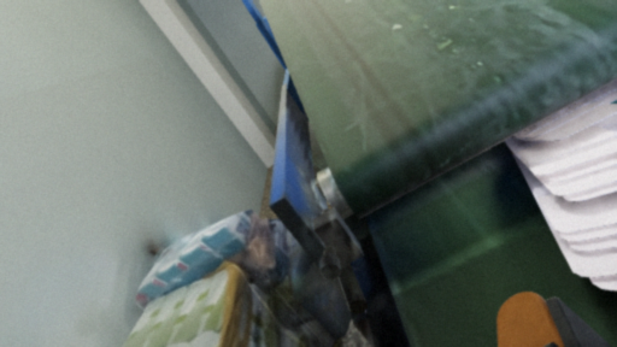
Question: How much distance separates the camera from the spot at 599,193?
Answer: ~17 cm.

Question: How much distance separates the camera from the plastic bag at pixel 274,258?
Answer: ~103 cm.

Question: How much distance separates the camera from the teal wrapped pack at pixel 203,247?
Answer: ~97 cm.

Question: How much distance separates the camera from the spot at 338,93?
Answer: ~30 cm.

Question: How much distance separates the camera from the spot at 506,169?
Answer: ~28 cm.

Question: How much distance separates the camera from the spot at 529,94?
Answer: ~22 cm.

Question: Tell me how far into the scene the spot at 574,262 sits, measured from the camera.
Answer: ~16 cm.

